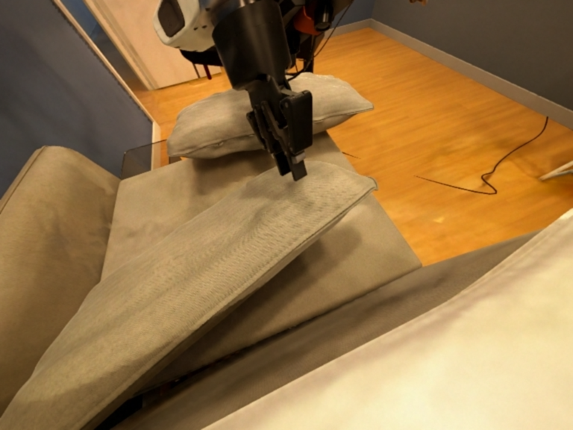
The actual distance between point (118, 103) and the grey pillow @ (159, 280) is close to 1644 millimeters.
The camera depth at the grey pillow @ (159, 280) is 276 millimeters.
Point (118, 103) is at a depth of 1217 millimeters.
